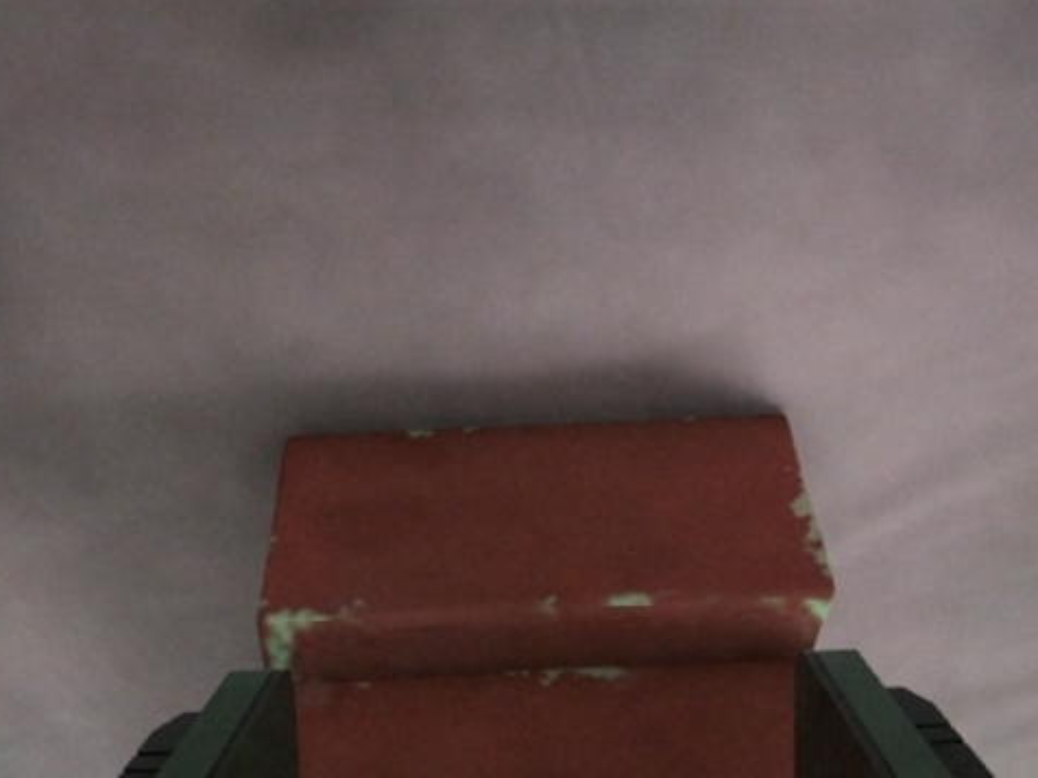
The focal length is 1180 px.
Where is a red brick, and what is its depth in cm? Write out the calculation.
Pixel: (749, 550)
Edge pixels: (266, 559), (822, 534)
Apparent size = sqrt((822 - 266)**2 + (559 - 534)**2) = 557 px
True size ~ 11.3 cm
Depth = focal length * true size / apparent size = 1180 * 11.3 / 557 = 23.9 cm
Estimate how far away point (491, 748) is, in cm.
22.7
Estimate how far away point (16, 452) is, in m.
0.269
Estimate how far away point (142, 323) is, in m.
0.246
